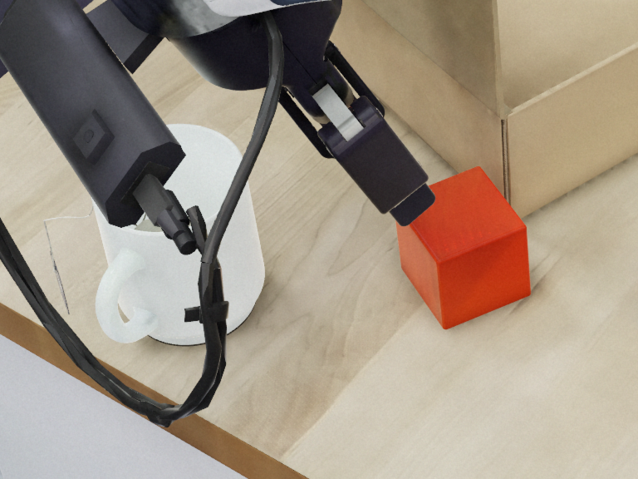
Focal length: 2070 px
- measured distance the point at (x=485, y=275) to the red block seen at (x=456, y=237): 2.7 centimetres
- camera depth of the red block seen at (x=456, y=237): 103.3 centimetres
- deeper of the point at (x=144, y=133) and the point at (x=470, y=469): The point at (x=470, y=469)
